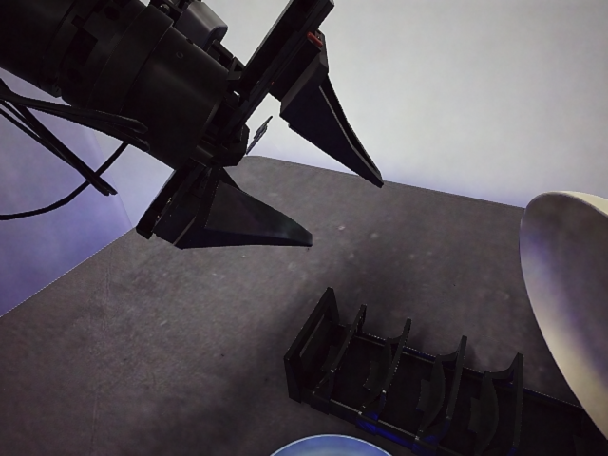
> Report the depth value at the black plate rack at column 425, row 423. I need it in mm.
Approx. 401 mm
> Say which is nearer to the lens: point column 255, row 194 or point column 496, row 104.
Point column 496, row 104
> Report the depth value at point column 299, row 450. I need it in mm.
Approx. 395 mm
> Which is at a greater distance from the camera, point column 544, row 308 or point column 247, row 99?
Point column 544, row 308
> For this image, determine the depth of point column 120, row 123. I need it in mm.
Approx. 146 mm
